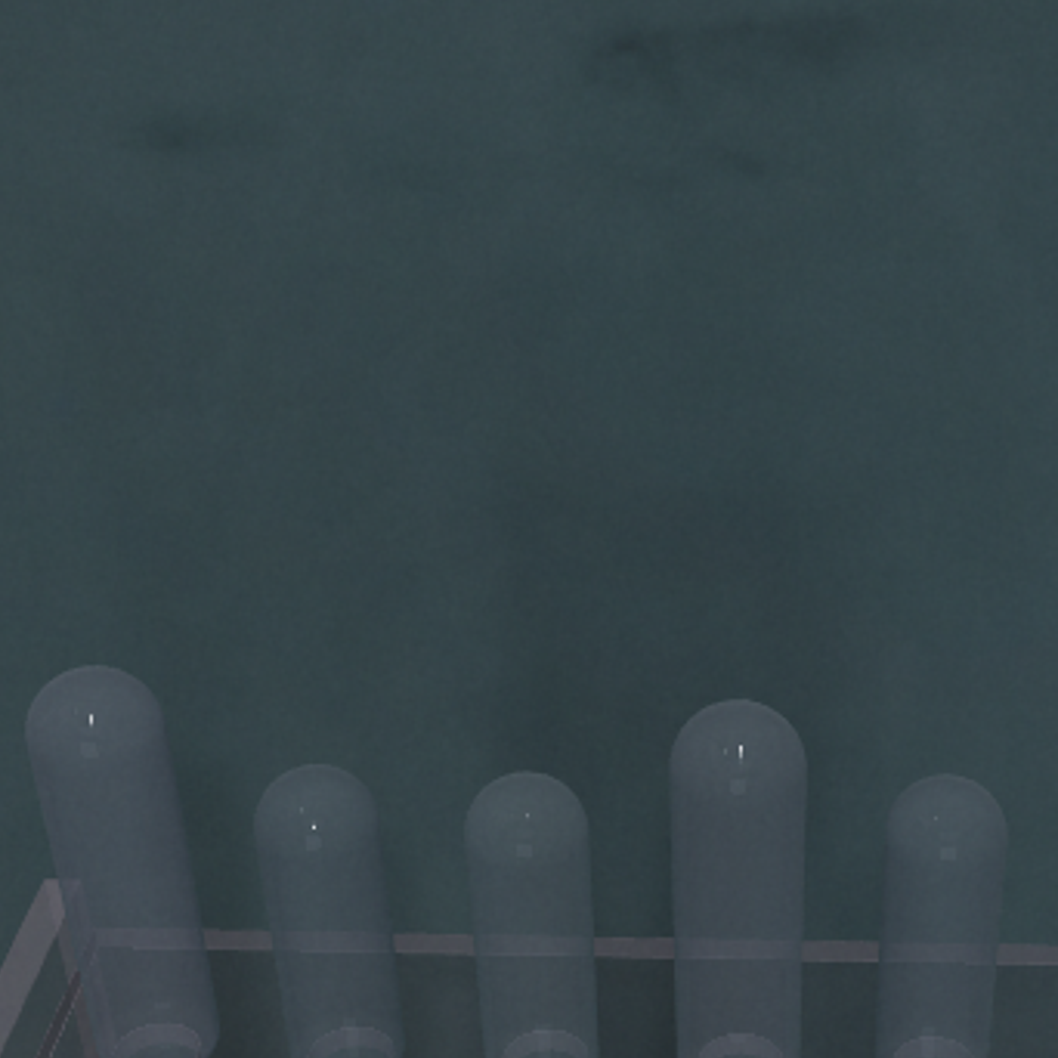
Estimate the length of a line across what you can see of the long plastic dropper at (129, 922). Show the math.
Real size ≈ 1.4 cm
Opposite edges: (71, 936), (197, 908)
Apparent size = √((197 − 71)² + (936 − 908)²) = 129 px
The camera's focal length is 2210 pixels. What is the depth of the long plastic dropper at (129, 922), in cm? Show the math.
Depth = focal length × real size ÷ apparent size = 2210 × 1.4 ÷ 129 = 24.0 cm
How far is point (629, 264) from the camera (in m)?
0.255
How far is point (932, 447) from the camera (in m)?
0.271
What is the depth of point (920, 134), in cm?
24.8
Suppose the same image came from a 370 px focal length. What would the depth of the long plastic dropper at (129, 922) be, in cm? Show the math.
Depth = focal length × real size ÷ apparent size = 370 × 1.4 ÷ 129 = 4.0 cm
